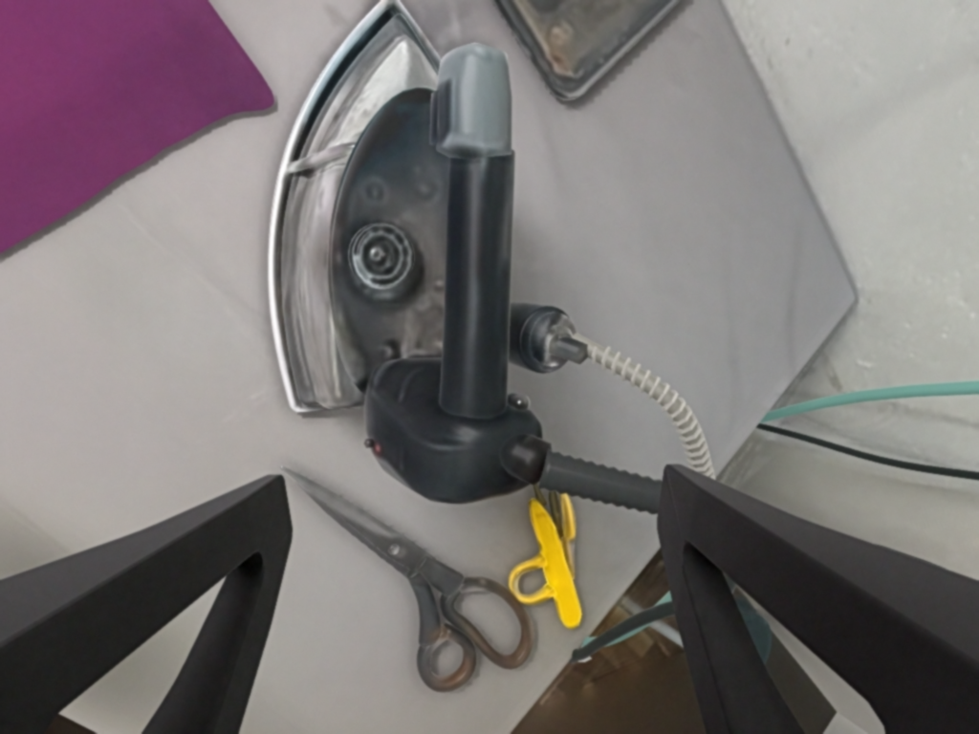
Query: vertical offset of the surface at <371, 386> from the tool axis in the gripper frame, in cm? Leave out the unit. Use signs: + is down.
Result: 5.9
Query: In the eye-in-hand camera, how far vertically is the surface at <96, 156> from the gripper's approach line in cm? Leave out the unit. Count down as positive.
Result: -3.9
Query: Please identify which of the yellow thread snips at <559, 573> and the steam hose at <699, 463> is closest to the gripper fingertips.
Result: steam hose
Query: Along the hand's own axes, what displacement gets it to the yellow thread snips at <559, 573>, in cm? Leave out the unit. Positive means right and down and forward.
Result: [5.3, 24.6, 24.5]
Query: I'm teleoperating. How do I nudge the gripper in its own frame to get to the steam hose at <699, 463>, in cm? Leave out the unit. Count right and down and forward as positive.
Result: [9.6, 8.2, 13.7]
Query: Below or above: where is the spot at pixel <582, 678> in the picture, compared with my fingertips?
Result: below
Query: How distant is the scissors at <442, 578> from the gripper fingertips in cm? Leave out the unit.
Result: 30.7
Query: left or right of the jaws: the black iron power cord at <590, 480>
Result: right
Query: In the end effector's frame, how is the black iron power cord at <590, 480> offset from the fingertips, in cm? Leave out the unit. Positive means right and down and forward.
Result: [4.3, 7.2, 11.0]
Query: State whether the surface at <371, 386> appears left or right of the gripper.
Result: left
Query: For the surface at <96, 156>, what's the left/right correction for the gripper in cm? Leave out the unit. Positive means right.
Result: -18.0
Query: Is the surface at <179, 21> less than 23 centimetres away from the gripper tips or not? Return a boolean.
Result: false
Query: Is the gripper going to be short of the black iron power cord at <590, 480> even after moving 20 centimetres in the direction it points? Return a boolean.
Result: false
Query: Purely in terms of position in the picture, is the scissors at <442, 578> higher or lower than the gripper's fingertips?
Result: lower
